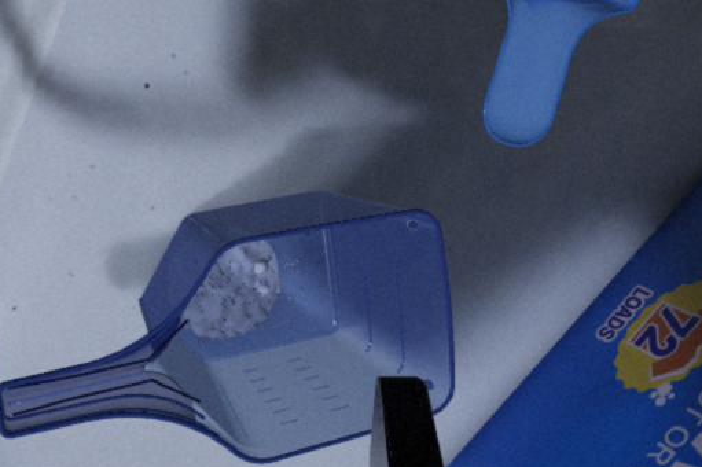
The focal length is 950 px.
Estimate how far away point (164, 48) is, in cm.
30.7
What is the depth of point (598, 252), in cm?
36.7
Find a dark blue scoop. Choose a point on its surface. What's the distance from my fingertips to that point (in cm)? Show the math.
Where the fingertips would meet: at (175, 391), depth ≈ 14.0 cm
Dark blue scoop: at (326, 323), depth ≈ 33.9 cm
Ahead = object depth - fingertip depth = 33.9 - 14.0 = 19.9 cm
Right of the fingertips ≈ 3.3 cm
Down from the fingertips ≈ 2.5 cm
Straight-line distance = sqrt(ahead^2 + right^2 + down^2) = sqrt(19.9^2 + 3.3^2 + 2.5^2) = 20.3 cm
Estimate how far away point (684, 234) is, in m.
0.358
